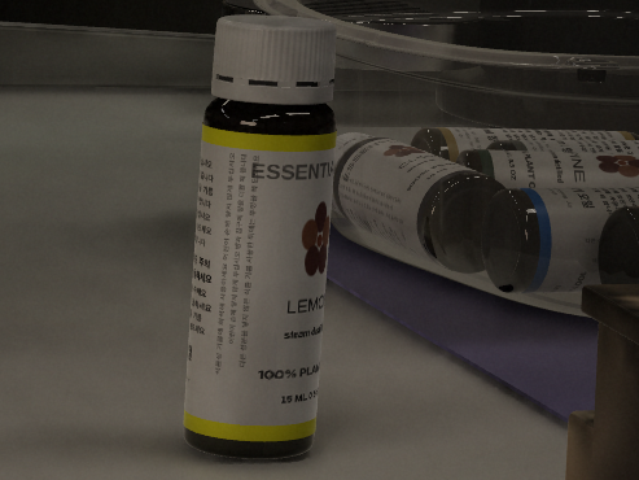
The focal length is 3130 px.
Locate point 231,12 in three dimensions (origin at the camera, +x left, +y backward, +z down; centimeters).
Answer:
(3.0, -105.1, -7.7)

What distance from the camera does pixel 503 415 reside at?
606mm

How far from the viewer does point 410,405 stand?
2.005 ft

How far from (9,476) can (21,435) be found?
32mm

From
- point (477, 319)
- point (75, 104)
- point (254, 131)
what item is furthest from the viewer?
point (75, 104)

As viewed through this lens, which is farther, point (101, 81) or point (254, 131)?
point (101, 81)

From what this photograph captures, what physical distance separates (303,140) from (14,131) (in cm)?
44.3

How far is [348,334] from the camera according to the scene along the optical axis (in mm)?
680

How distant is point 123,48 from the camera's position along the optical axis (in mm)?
1107

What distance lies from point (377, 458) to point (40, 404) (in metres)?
0.071

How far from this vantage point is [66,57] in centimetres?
109.9

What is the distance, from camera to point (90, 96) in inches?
42.55

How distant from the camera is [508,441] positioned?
584 millimetres

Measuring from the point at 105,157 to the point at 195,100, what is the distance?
6.16 inches

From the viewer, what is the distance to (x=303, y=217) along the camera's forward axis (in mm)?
550

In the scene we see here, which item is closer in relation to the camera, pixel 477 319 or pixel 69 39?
pixel 477 319

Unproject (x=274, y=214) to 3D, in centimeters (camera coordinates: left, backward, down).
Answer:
(0.8, -54.8, -0.4)

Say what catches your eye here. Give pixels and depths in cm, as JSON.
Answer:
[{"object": "vial", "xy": [240, 306], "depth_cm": 55.1}]
